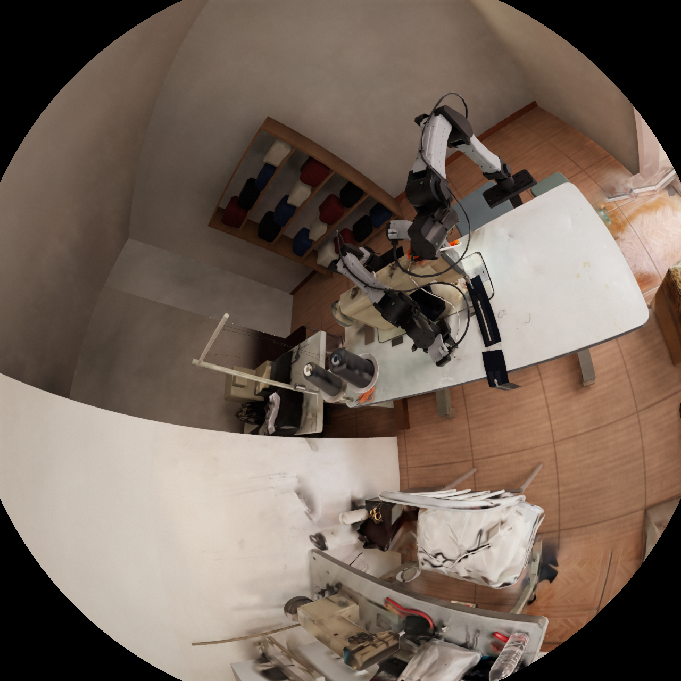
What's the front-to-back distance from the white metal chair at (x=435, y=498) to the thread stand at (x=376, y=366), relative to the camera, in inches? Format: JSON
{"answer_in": 9}

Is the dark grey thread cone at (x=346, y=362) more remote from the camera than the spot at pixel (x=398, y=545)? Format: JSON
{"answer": false}

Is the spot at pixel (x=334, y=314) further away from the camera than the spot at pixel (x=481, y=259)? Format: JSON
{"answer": true}

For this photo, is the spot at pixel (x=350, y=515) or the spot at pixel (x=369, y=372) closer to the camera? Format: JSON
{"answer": "spot at pixel (x=369, y=372)"}

